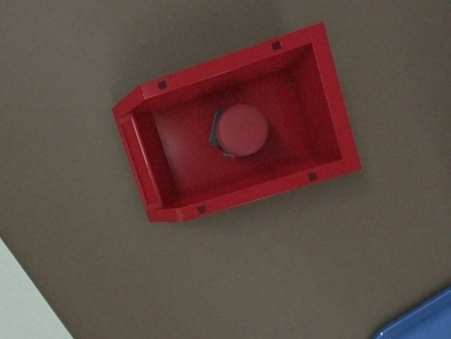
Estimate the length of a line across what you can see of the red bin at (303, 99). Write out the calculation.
Physical size ≈ 18.3 cm
Opposite edges: (128, 159), (342, 95)
Size in the image = √((342 − 128)² + (159 − 95)²) = 223 px
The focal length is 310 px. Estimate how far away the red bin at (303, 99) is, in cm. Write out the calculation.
Depth = focal length × physical size ÷ size in the image = 310 × 18.3 ÷ 223 = 25.4 cm
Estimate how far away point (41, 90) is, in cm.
31.9
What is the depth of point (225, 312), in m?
0.33
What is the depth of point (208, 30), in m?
0.30
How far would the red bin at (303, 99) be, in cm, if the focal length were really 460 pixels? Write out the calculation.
Depth = focal length × physical size ÷ size in the image = 460 × 18.3 ÷ 223 = 37.7 cm
